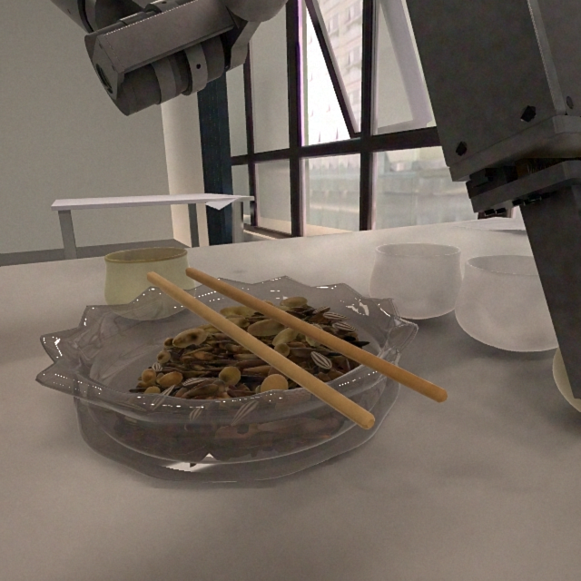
1. Which sits further from the lens, point 536,44 or point 85,464?
point 85,464
2. Give the depth of the wooden chopstick at 280,361 relative to the camera. Use centimeters. Leave out the unit.
16.5
3. If I'm looking through this camera, how far away is point 460,32? Use centimeters. Leave out the unit.
15.8
